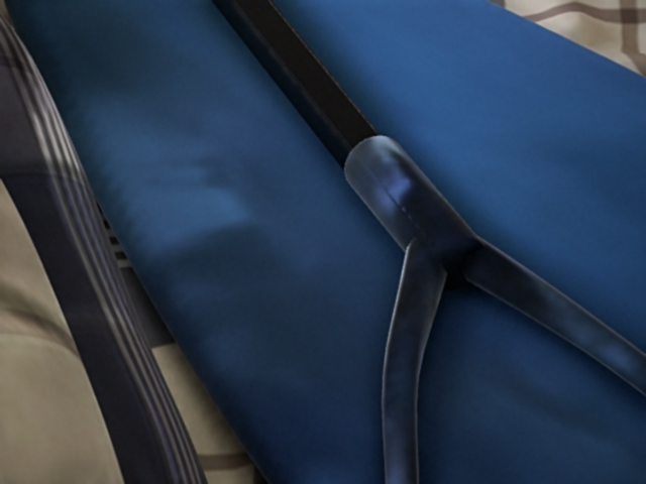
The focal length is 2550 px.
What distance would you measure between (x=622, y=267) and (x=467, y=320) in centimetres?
7.9

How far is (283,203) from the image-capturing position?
3.654 feet

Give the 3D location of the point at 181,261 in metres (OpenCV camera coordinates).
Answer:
(-0.060, 0.008, 1.080)

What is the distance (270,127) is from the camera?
1158 millimetres

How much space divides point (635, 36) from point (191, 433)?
38.8 centimetres

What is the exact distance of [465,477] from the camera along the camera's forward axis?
98.0 centimetres

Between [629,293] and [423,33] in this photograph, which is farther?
[423,33]

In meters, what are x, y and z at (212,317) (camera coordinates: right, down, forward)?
(-0.046, 0.031, 1.052)

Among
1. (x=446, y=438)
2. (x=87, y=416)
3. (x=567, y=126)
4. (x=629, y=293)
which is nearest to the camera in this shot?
(x=87, y=416)

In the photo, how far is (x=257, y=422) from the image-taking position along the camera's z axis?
1.005 meters

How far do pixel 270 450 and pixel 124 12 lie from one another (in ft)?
1.026

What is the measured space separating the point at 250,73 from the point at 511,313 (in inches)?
8.08

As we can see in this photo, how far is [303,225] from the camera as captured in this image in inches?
43.37

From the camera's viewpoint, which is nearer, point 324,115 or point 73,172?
point 73,172

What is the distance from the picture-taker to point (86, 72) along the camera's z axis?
1.191m

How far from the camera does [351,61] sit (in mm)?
1204

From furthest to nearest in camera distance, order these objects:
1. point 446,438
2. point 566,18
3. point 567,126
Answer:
point 566,18 > point 567,126 > point 446,438

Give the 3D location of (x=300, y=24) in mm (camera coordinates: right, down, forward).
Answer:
(-11, -105, 1227)

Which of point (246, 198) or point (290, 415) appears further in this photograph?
point (246, 198)

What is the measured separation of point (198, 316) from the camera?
105.3 centimetres

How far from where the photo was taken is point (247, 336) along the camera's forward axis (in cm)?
104.3

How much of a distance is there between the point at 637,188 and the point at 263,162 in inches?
6.56

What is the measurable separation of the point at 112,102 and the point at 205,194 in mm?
83
